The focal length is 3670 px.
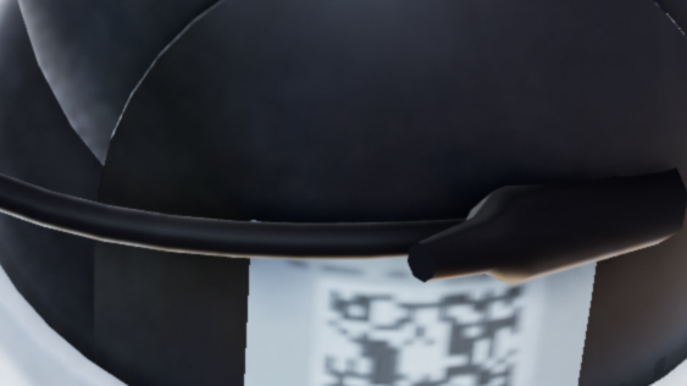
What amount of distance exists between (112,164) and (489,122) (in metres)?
0.044

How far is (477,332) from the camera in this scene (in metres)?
0.414

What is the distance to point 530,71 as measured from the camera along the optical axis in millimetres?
393

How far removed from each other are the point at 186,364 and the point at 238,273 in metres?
0.020

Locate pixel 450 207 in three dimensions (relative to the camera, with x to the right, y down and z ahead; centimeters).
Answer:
(1.2, 0.2, 40.0)

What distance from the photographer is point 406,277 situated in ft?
1.331

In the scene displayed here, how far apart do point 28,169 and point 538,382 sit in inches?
2.61

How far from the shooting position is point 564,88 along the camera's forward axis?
0.395 metres

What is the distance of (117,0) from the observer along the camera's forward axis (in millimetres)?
403

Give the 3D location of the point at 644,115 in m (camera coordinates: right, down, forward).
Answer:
(0.033, -0.008, 0.402)

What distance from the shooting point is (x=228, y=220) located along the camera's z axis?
1.319 feet

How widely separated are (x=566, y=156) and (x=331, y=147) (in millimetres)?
26

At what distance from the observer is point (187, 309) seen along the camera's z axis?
0.418m

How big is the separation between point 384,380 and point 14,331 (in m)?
0.049

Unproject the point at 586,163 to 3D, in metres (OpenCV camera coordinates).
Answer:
(0.027, -0.003, 0.402)

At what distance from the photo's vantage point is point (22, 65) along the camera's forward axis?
1.457 feet

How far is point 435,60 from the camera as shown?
15.37 inches

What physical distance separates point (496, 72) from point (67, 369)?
73mm
